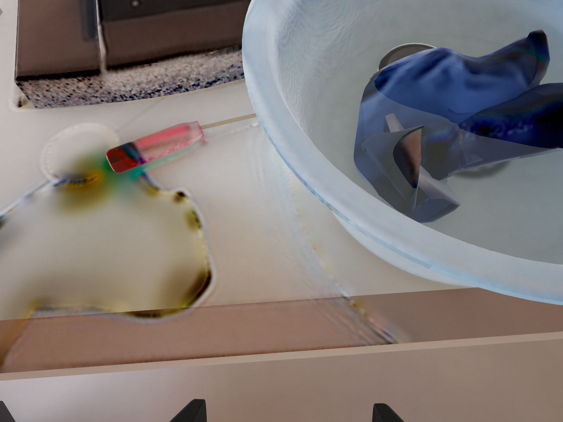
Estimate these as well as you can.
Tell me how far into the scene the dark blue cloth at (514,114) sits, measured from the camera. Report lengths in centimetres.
Approx. 23.7 centimetres

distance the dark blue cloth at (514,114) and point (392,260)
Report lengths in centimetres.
Approx. 10.9 centimetres

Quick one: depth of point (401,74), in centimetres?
Approx. 25.9 centimetres

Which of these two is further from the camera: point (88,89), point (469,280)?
Point (88,89)

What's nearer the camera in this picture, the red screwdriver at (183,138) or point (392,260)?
Point (392,260)

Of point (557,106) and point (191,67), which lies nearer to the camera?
Point (557,106)

